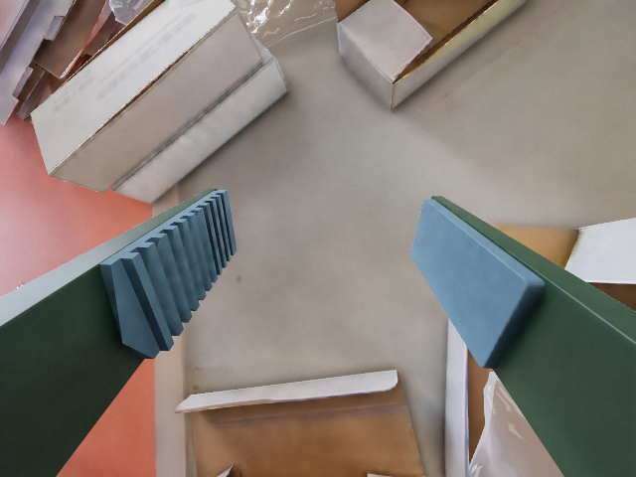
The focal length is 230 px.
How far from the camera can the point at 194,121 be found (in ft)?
0.779

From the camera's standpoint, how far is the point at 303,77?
272mm

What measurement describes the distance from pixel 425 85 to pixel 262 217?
22.1cm

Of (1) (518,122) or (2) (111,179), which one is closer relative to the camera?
(1) (518,122)

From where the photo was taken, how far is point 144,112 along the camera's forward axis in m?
0.208

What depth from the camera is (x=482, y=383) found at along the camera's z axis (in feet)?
0.641

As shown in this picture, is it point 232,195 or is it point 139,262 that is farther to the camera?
point 232,195

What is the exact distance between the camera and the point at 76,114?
8.34 inches

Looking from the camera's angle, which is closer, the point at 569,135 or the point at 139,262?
the point at 139,262

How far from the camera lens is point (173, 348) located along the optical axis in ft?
0.848

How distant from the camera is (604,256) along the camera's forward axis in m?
0.162

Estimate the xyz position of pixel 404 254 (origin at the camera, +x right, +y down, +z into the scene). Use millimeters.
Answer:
(84, 16, 224)

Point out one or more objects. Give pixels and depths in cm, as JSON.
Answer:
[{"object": "white cardboard box", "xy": [166, 160], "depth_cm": 25.2}]

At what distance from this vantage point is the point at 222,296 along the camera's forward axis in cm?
25.6

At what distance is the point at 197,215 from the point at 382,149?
0.223 metres

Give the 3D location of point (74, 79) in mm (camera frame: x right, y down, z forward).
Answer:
(-238, -155, 226)

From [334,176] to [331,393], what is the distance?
20.3 cm

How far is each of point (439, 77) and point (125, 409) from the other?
49.7 centimetres
